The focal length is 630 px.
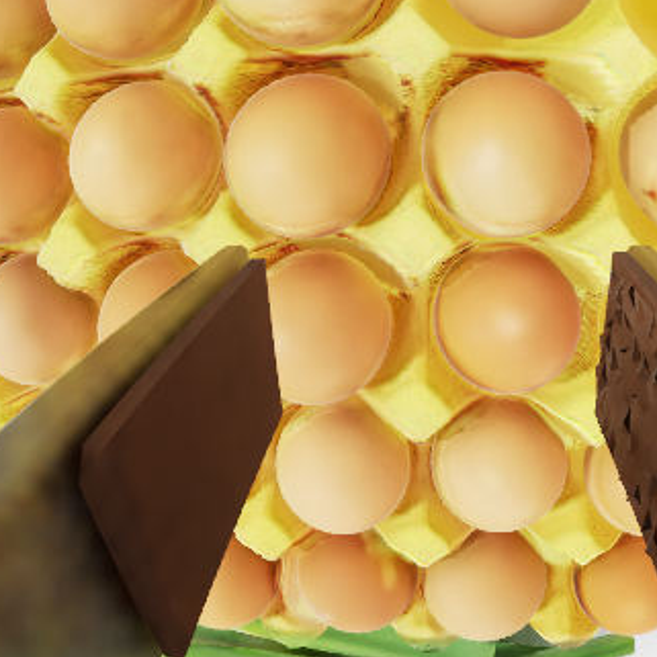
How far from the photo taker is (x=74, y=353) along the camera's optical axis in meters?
0.190

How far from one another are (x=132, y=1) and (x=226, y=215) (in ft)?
0.201

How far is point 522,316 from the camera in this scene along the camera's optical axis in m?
0.149

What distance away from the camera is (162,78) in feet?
0.544

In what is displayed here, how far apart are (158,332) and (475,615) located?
0.167 meters

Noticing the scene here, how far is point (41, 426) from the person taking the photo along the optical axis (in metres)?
0.043

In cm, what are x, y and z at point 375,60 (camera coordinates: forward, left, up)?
(13.9, -0.9, 6.3)

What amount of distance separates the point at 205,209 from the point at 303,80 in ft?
0.163

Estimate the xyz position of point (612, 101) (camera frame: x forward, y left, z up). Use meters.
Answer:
(0.133, -0.066, 0.056)

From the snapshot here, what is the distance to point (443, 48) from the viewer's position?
132mm

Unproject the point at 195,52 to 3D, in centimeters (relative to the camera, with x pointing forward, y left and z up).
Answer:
(14.1, 3.4, 6.6)

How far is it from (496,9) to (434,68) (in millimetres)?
20

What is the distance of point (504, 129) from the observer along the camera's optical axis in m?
0.130

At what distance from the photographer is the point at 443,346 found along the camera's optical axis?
0.547ft

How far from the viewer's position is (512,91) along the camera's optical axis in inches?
5.22

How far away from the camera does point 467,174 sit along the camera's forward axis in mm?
137

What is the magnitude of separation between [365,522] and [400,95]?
0.396 ft
